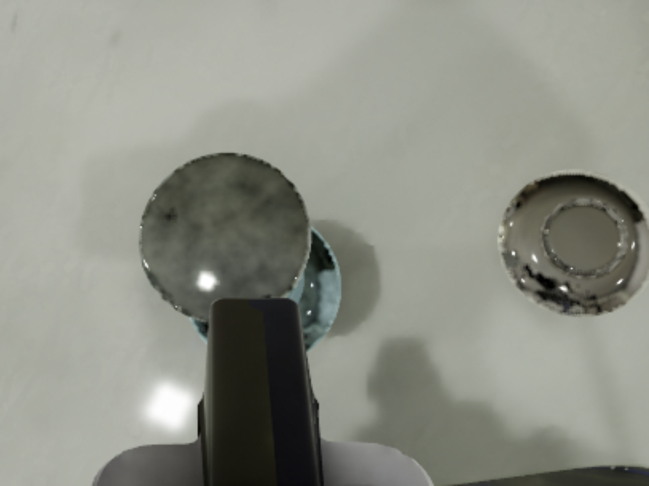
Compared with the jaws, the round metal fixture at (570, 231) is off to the right.
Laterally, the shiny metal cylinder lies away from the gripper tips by 0.5 centimetres left.
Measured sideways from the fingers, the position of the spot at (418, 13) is 6.1 centimetres right.
